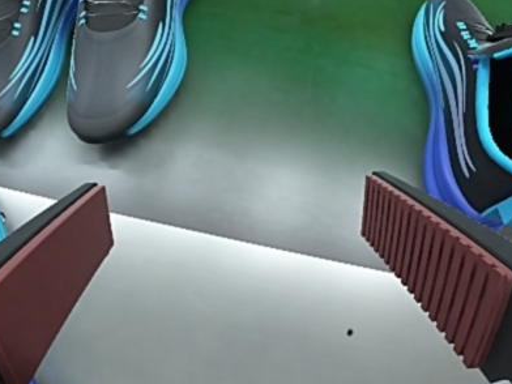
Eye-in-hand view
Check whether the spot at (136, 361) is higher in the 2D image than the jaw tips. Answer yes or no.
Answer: no
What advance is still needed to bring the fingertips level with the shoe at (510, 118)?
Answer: approximately 14 cm
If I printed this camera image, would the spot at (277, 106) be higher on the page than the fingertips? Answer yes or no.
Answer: yes
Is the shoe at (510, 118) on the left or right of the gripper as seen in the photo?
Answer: right
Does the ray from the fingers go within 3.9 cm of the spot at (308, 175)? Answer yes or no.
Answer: no
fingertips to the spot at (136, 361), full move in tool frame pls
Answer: left by 7 cm, down by 15 cm, forward by 8 cm
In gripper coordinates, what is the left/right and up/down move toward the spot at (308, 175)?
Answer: right by 6 cm, down by 3 cm
